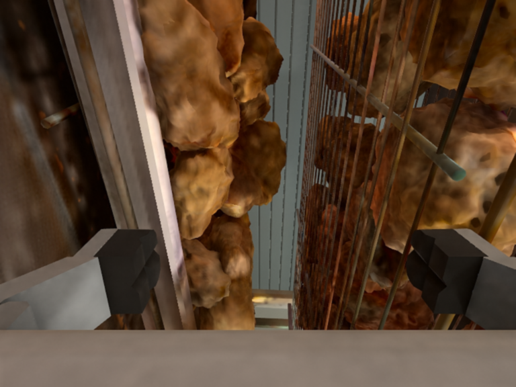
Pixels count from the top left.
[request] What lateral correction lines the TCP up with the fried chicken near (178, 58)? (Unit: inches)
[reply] left 1.4in
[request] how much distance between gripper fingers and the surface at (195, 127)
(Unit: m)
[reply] approximately 0.058m
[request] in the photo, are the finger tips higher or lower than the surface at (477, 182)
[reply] lower
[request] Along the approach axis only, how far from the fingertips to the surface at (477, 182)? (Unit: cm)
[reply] approximately 2.7cm
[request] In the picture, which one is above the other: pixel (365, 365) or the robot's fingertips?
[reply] the robot's fingertips
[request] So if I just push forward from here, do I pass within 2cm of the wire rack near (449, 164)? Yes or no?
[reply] no
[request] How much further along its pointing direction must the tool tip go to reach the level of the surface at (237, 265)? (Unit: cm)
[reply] approximately 5.8cm
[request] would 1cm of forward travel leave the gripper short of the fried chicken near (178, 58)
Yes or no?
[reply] yes
